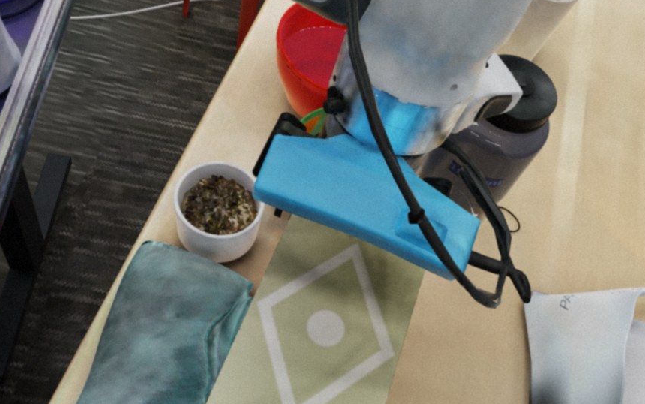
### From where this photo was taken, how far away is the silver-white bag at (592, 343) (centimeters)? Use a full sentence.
The silver-white bag at (592, 343) appears at a camera distance of 59.3 cm.

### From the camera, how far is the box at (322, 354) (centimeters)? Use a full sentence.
In camera coordinates, the box at (322, 354) has a depth of 45.1 cm.

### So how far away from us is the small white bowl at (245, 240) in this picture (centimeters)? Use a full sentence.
The small white bowl at (245, 240) has a depth from the camera of 61.6 cm.

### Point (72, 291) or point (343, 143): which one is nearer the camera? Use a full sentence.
In the comparison between point (72, 291) and point (343, 143), the closer to the camera is point (343, 143).

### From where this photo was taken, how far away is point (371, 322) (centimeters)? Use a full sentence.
In this image, the depth of point (371, 322) is roughly 47.0 cm.

